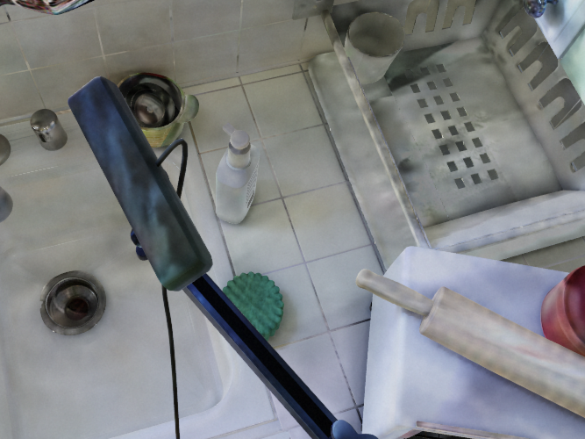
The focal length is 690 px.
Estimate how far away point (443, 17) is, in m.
1.189
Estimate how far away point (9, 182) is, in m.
1.084
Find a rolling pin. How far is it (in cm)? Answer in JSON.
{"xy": [539, 368], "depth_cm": 75.2}
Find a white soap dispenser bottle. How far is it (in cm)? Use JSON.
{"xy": [233, 183], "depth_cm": 96.3}
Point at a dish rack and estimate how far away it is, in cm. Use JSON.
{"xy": [558, 192], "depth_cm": 111.2}
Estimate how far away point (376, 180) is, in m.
1.126
